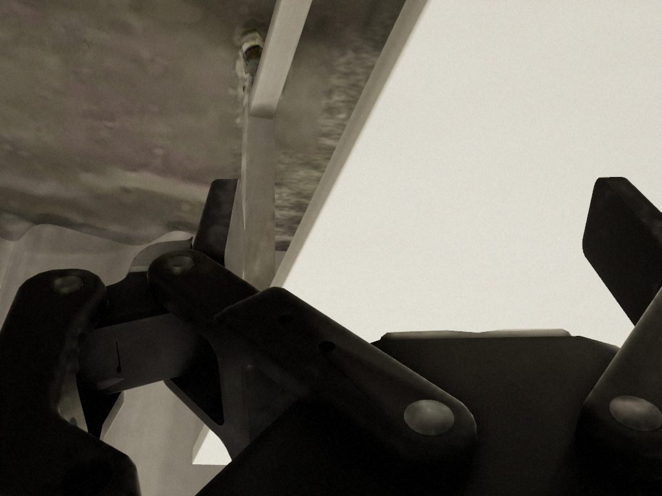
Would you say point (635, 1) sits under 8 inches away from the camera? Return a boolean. False
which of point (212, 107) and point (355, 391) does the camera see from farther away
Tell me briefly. Of the pair point (212, 107) and point (355, 391), the one farther out is point (212, 107).
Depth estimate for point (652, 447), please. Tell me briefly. The range from the camera to point (652, 447) is 3.0 inches.
